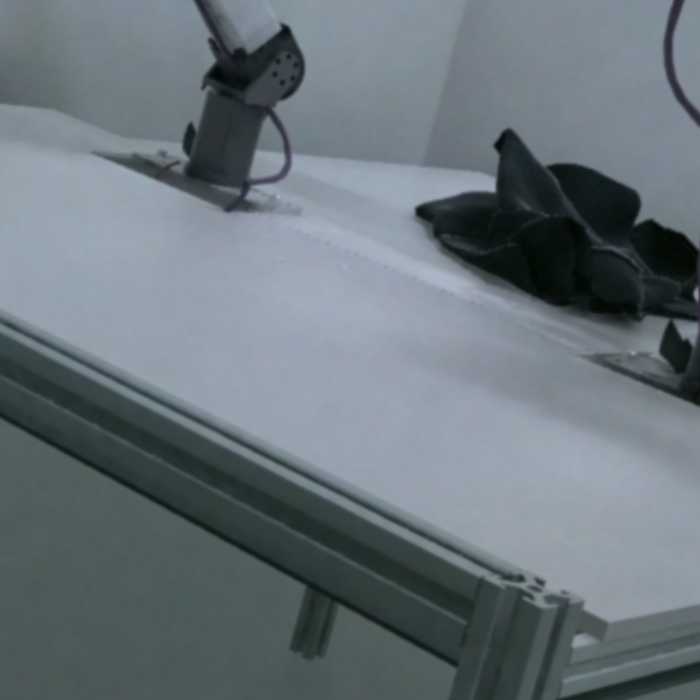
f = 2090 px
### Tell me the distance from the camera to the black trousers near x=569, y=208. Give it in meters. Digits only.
2.21

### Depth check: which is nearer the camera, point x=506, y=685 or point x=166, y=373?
point x=506, y=685

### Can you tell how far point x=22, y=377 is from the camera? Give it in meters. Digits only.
1.29

